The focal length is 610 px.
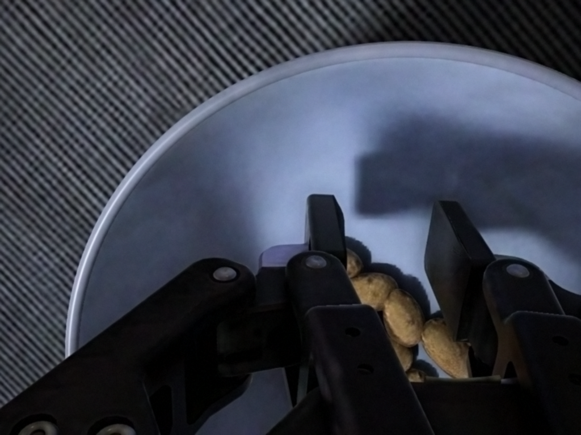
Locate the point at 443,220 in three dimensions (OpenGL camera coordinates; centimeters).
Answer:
(3.9, -0.1, -15.7)

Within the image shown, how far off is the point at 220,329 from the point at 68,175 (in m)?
0.117

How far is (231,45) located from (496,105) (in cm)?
8.7

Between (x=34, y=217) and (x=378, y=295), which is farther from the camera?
(x=34, y=217)

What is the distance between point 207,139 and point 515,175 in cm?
8.8

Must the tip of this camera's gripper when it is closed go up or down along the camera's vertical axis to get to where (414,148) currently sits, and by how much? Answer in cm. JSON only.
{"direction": "up", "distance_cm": 2.3}

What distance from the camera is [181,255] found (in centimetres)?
17.8

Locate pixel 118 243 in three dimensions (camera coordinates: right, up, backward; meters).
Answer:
(-0.041, -0.006, -0.145)

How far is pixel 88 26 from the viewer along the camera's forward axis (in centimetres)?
19.6

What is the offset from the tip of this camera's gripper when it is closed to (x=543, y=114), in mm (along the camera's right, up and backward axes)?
(33, 27, 30)

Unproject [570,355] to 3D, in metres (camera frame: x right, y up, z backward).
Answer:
(0.042, -0.021, -0.092)

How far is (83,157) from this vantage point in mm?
207

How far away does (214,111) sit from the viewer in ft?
0.407

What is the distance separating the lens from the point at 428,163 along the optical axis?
184mm

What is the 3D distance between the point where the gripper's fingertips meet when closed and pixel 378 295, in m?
0.030

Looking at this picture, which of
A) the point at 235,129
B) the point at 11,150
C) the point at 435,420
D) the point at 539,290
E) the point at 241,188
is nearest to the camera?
the point at 435,420

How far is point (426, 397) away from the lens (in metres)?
0.093

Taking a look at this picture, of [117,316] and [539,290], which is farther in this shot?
[117,316]

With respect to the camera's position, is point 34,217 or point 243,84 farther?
point 34,217

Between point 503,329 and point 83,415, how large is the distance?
7.1 centimetres

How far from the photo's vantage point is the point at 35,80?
0.664 ft

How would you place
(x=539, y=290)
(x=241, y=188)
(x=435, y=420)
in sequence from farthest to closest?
1. (x=241, y=188)
2. (x=539, y=290)
3. (x=435, y=420)

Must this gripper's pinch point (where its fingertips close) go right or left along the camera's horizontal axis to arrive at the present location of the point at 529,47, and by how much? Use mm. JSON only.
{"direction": "right", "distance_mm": 48}

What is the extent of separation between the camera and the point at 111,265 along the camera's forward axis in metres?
0.147

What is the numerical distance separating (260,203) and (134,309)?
8.8cm

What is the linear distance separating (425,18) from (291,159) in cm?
6.0

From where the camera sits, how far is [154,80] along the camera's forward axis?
19.8cm
